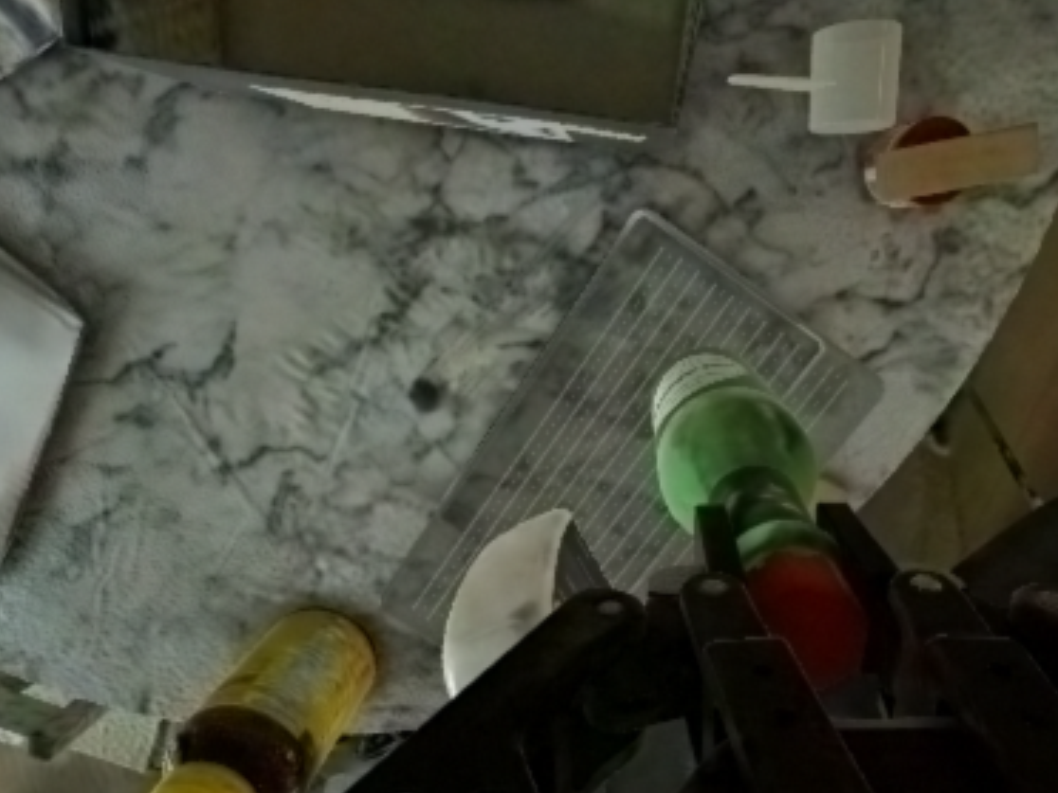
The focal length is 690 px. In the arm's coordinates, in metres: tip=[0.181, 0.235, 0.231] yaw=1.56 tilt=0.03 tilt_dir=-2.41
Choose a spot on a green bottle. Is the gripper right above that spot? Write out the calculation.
Green bottle: at (709, 399)
Where the gripper would land: (711, 403)
Offset right in the image ≈ -0.010 m
Offset up in the image ≈ 0.022 m
Image right, in the arm's axes = (cos(yaw), sin(yaw)) = (cos(1.56), sin(1.56)) = (0.011, 1.000)
Image up, in the arm's axes = (-sin(yaw), cos(yaw)) = (-1.000, 0.011)
Move = offset right * image right + offset up * image up = -0.010 * (0.011, 1.000) + 0.022 * (-1.000, 0.011) = (-0.022, -0.010) m
New position = tip + move = (0.181, 0.235) + (-0.022, -0.010) = (0.159, 0.225) m
Distance to move = sqrt((-0.022)^2 + (-0.010)^2) = 0.024 m
Lined up (within 0.02 m)? 0.024 >= 0.02, so no
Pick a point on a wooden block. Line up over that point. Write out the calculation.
Wooden block: at (976, 149)
Where the gripper would land: (711, 403)
Offset right in the image ≈ 0.136 m
Offset up in the image ≈ 0.109 m
Image right, in the arm's axes = (cos(yaw), sin(yaw)) = (cos(1.56), sin(1.56)) = (0.011, 1.000)
Image up, in the arm's axes = (-sin(yaw), cos(yaw)) = (-1.000, 0.011)
Move = offset right * image right + offset up * image up = 0.136 * (0.011, 1.000) + 0.109 * (-1.000, 0.011) = (-0.108, 0.137) m
New position = tip + move = (0.181, 0.235) + (-0.108, 0.137) = (0.073, 0.372) m
Distance to move = sqrt((-0.108)^2 + 0.137^2) = 0.174 m
Lined up before the move (within 0.02 m)? 0.174 >= 0.02, so no
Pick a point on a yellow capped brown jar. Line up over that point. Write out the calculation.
Yellow capped brown jar: at (291, 717)
Where the gripper would land: (711, 403)
Offset right in the image ≈ -0.237 m
Offset up in the image ≈ -0.196 m
Image right, in the arm's axes = (cos(yaw), sin(yaw)) = (cos(1.56), sin(1.56)) = (0.011, 1.000)
Image up, in the arm's axes = (-sin(yaw), cos(yaw)) = (-1.000, 0.011)
Move = offset right * image right + offset up * image up = -0.237 * (0.011, 1.000) + (-0.196) * (-1.000, 0.011) = (0.193, -0.239) m
New position = tip + move = (0.181, 0.235) + (0.193, -0.239) = (0.374, -0.004) m
Distance to move = sqrt(0.193^2 + (-0.239)^2) = 0.307 m
Lined up before the move (within 0.02 m)? 0.307 >= 0.02, so no
